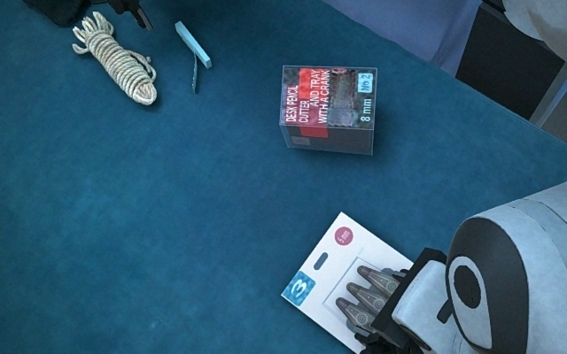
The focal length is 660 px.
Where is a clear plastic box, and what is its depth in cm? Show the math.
Position in the image: (337, 111)
Opposite edges: (280, 105), (374, 111)
Apparent size = √((374 - 280)² + (111 - 105)²) = 94 px
Actual size ≈ 11.3 cm
Distance from the camera = focal length × actual size / apparent size = 660 × 11.3 / 94 = 79.3 cm
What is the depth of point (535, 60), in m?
0.926
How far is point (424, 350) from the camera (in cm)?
57.8
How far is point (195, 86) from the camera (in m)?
0.911
